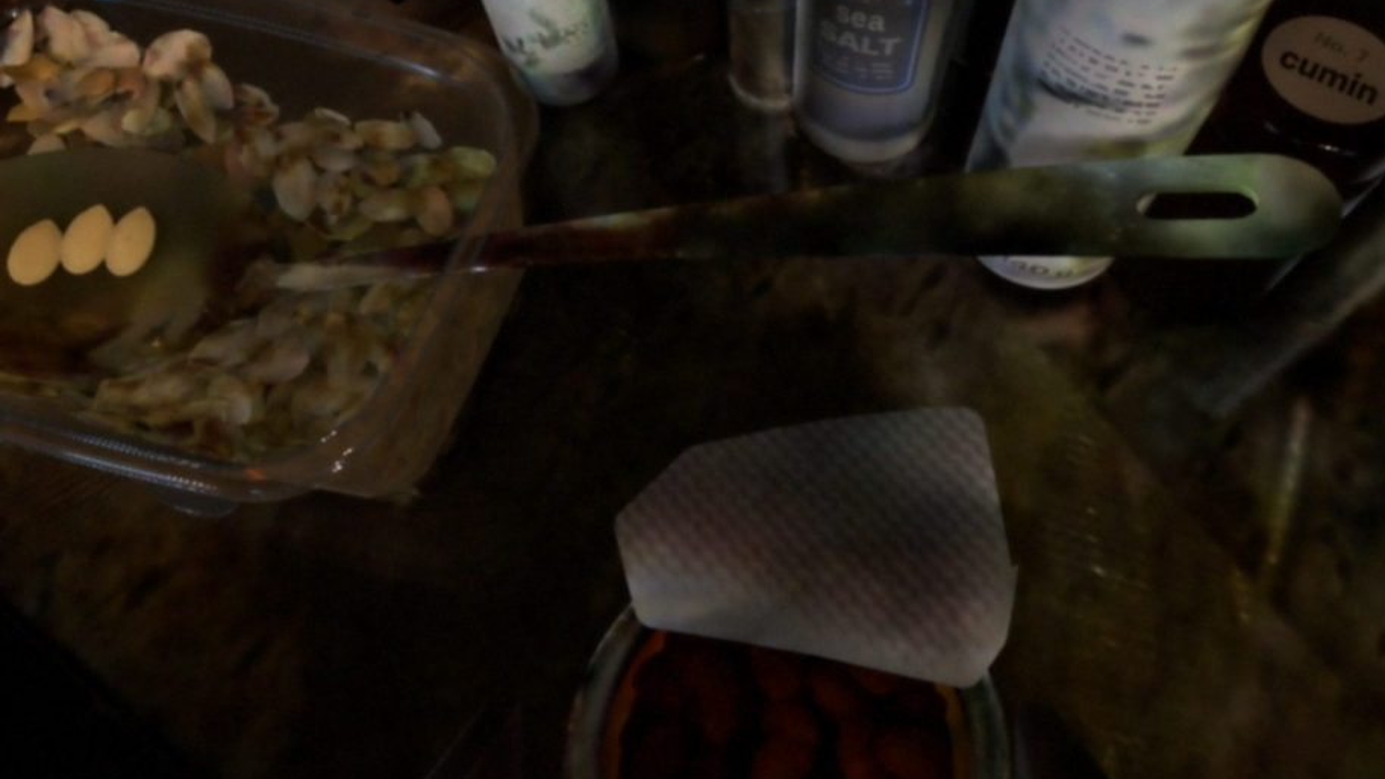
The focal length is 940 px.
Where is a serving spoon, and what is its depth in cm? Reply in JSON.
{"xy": [1293, 191], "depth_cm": 16.3}
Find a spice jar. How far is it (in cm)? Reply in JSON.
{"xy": [856, 70], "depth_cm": 26.7}
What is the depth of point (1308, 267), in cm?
26.8
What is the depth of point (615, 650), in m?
0.186
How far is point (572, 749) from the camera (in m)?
0.176
